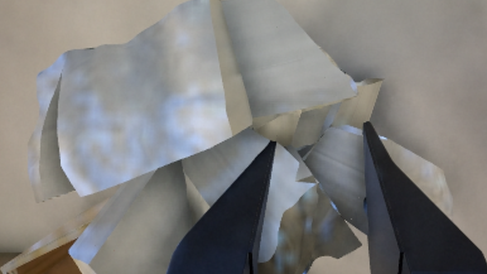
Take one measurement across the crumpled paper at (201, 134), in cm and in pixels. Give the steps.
Actual size ~ 11.3 cm
Endpoints: (31, 134), (362, 134)
Size in pixels = 362 - 31 = 331 px
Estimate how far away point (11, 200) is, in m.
0.42
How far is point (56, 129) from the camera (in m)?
0.15
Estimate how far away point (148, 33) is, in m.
0.16
